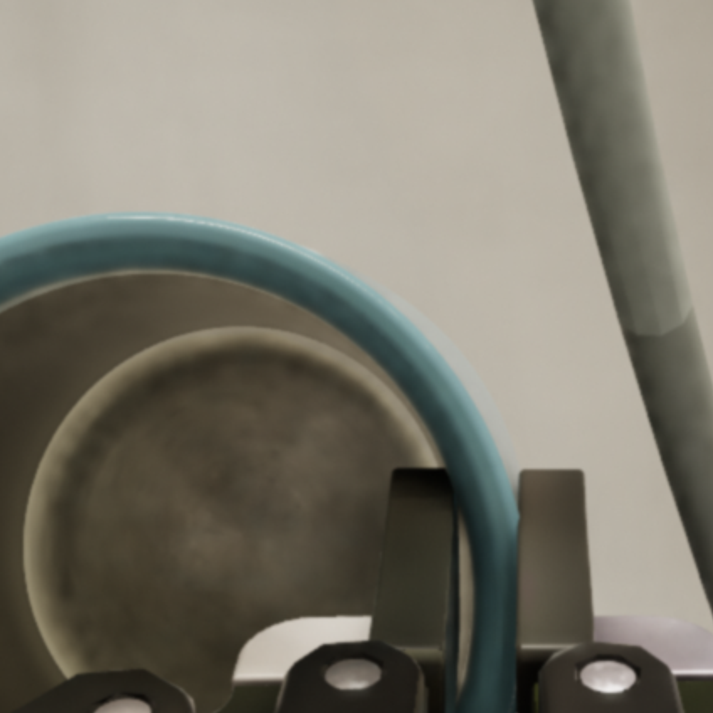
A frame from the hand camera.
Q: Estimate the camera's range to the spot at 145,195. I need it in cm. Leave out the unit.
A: 39.0
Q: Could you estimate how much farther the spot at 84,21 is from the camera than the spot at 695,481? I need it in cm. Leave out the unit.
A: 28.3
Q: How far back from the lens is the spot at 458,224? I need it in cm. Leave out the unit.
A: 39.3
